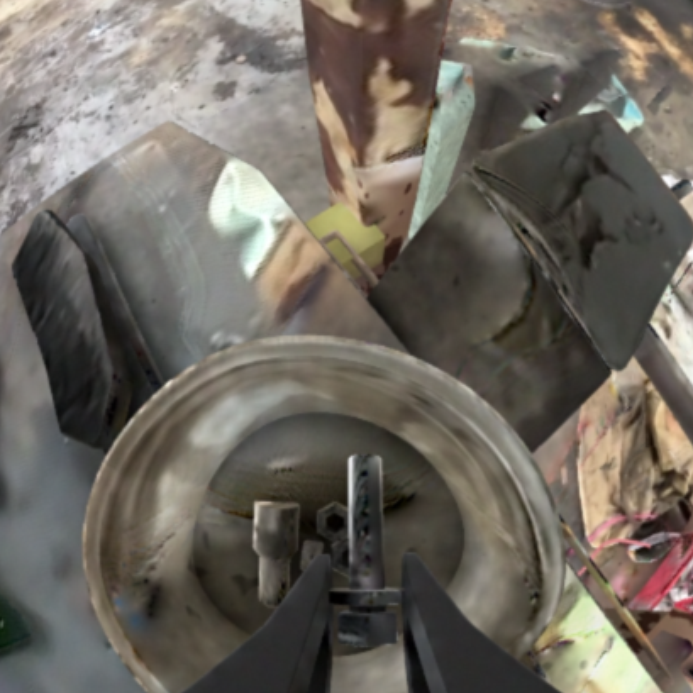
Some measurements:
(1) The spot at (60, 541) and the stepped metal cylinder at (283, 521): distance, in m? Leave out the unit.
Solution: 0.13
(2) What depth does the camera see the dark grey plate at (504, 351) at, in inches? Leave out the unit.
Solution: 7
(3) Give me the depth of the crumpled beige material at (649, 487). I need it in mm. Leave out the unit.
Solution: 613
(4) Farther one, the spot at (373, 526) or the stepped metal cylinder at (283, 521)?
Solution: stepped metal cylinder at (283, 521)
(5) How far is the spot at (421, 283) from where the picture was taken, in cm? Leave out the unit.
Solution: 21
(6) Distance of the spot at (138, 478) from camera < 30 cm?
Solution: yes
